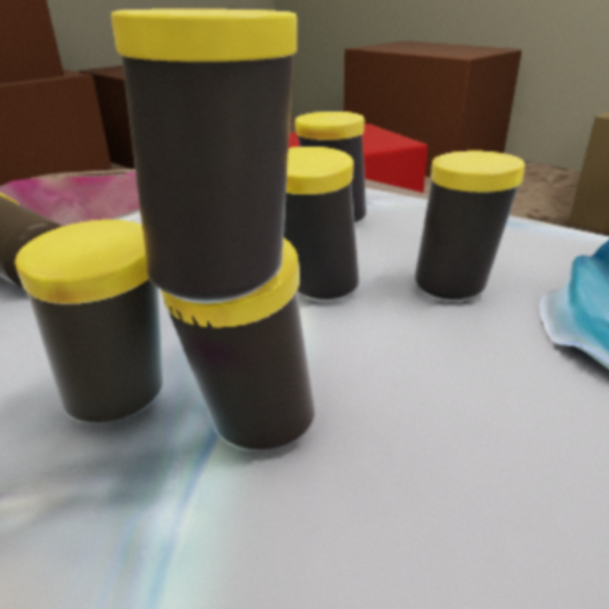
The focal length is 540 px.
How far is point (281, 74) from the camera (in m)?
0.093
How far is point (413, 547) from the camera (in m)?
0.117
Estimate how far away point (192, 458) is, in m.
0.139
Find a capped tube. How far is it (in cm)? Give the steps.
Pixel: (110, 381)
Edges: (73, 224), (125, 419)
Size in the image = sqrt((125 - 73)**2 + (419 - 224)**2) = 202 px
Physical size ~ 5.3 cm
Depth = focal length * physical size / size in the image = 540 * 5.3 / 202 = 14.2 cm
